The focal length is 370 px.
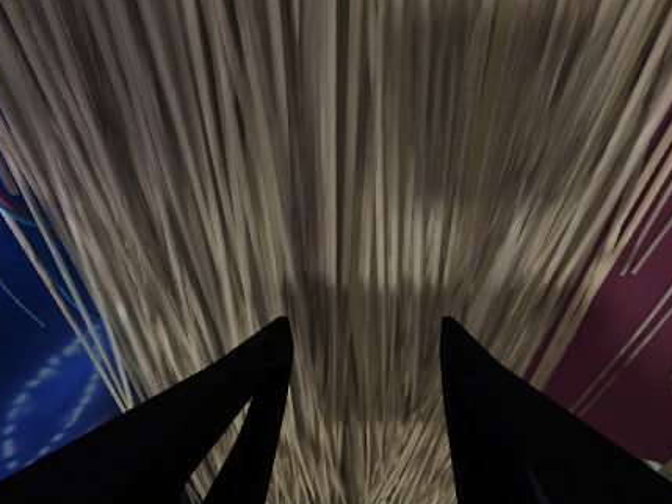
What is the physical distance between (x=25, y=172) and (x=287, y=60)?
3.03 inches

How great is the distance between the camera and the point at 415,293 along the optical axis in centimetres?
11.5

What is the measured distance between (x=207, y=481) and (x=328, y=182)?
20.2 centimetres

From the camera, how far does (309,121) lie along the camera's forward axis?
0.321ft

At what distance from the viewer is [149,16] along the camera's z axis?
0.274 ft

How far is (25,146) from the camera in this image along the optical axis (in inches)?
4.27

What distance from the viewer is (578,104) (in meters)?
0.081

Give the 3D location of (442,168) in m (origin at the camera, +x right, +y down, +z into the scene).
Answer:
(0.028, -0.021, 0.093)

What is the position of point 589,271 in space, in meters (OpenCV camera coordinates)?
(0.081, 0.006, 0.106)

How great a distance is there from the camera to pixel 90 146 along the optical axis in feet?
0.338

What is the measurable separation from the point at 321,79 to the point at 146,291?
9.3 centimetres

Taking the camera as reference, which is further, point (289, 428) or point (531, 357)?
point (289, 428)

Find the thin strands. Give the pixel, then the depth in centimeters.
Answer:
[519,27], 7.5 centimeters

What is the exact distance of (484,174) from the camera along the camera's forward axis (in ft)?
0.302

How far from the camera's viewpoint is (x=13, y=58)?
95 mm

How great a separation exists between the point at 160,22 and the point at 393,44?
5.1cm

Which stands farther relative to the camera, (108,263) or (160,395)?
(108,263)

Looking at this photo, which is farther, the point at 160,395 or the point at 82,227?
the point at 82,227
